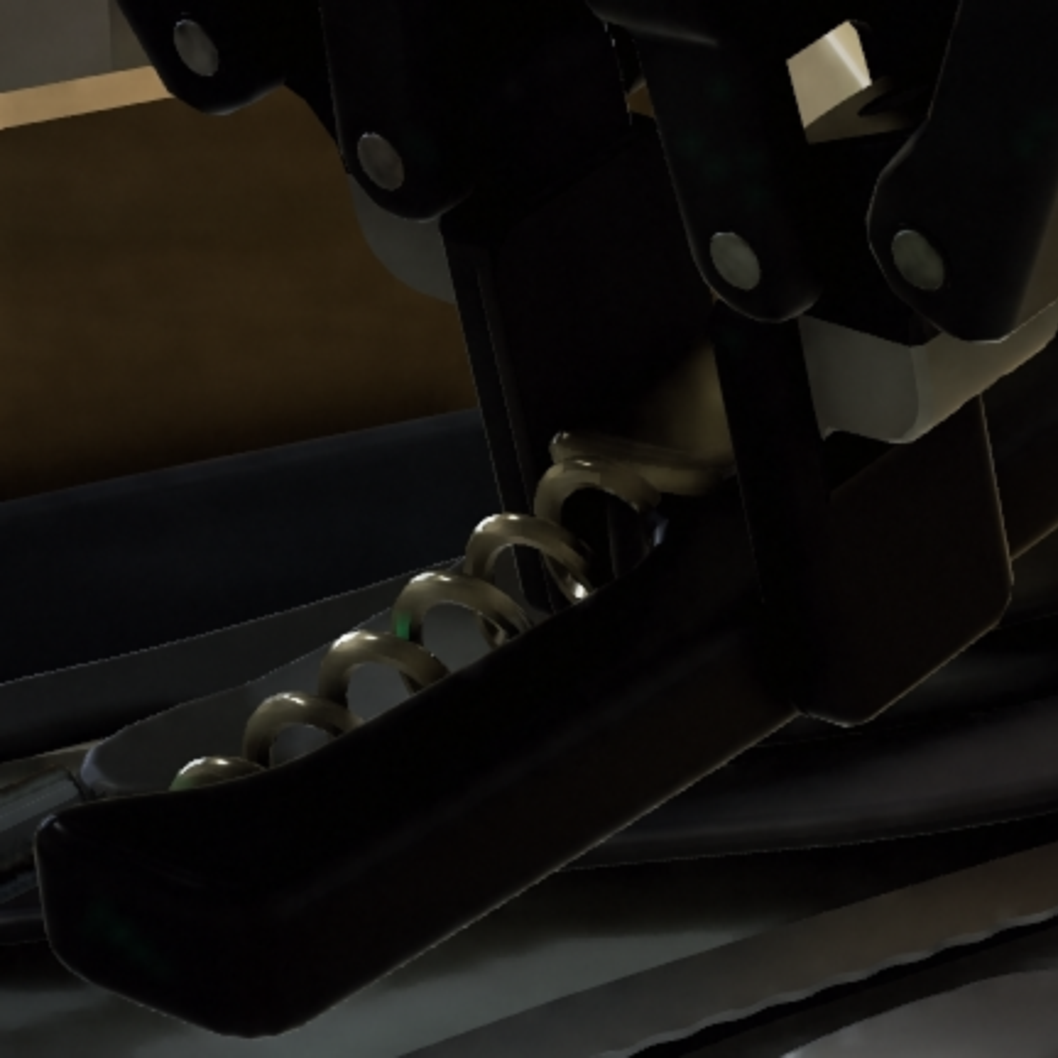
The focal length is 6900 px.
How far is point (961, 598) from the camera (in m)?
0.539
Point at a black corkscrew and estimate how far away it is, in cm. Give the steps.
Location: (446, 836)
Opposite edges: (373, 632), (541, 879)
Size in pixels = sqrt((541 - 373)**2 + (879 - 632)**2) = 299 px
Actual size ~ 2.3 cm
Distance from the camera = focal length * actual size / size in pixels = 6900 * 2.3 / 299 = 53.1 cm
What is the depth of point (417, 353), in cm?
99.6
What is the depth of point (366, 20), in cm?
52.3
